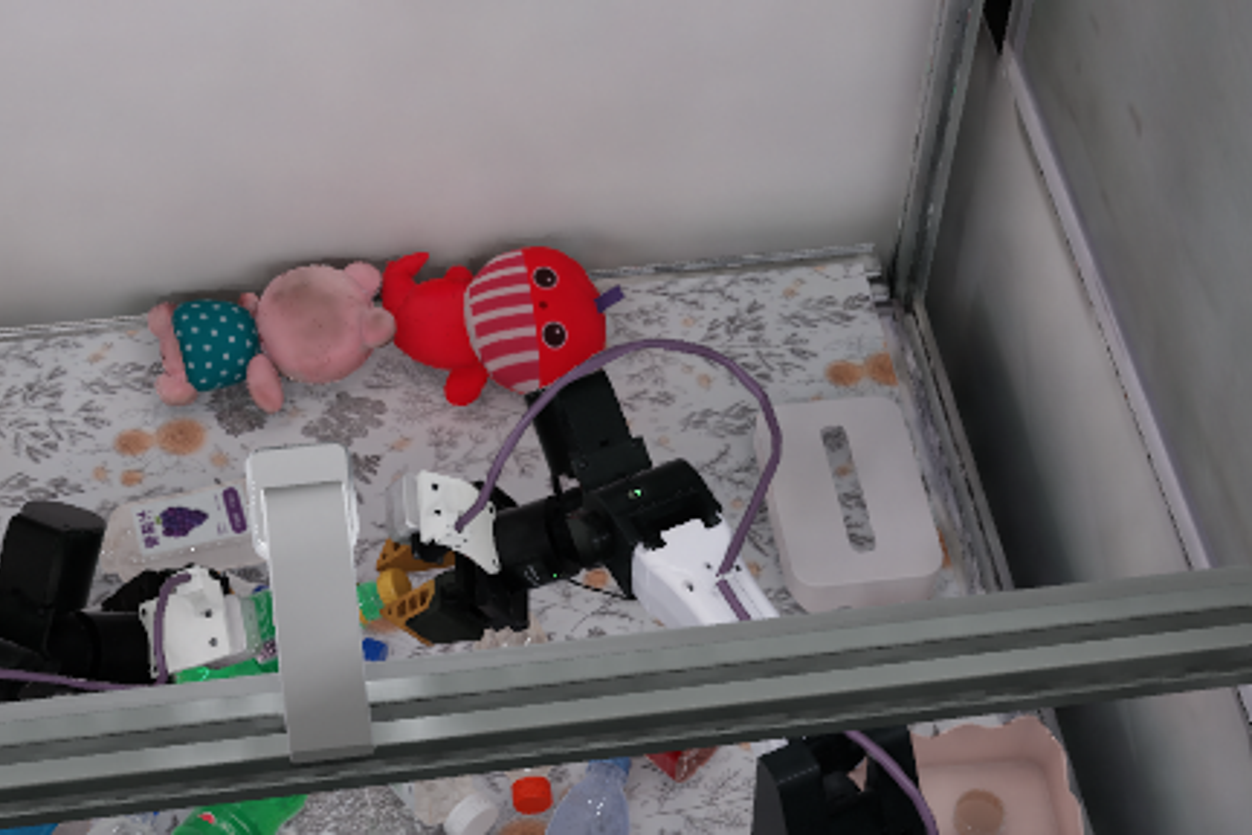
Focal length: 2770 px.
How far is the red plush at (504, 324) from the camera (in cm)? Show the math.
Physical size ≈ 11.3 cm
Edge pixels: (501, 255), (508, 388)
Size in pixels = √((508 − 501)² + (388 − 255)²) = 133 px
Distance = focal length × physical size / size in pixels = 2770 × 11.3 / 133 = 235.3 cm
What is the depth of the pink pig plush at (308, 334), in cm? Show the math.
Physical size ≈ 20.1 cm
Edge pixels: (162, 373), (391, 313)
Size in pixels = √((391 − 162)² + (373 − 313)²) = 237 px
Distance = focal length × physical size / size in pixels = 2770 × 20.1 / 237 = 234.9 cm
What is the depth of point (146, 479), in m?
2.32
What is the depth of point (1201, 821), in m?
2.11
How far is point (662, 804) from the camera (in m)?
2.13
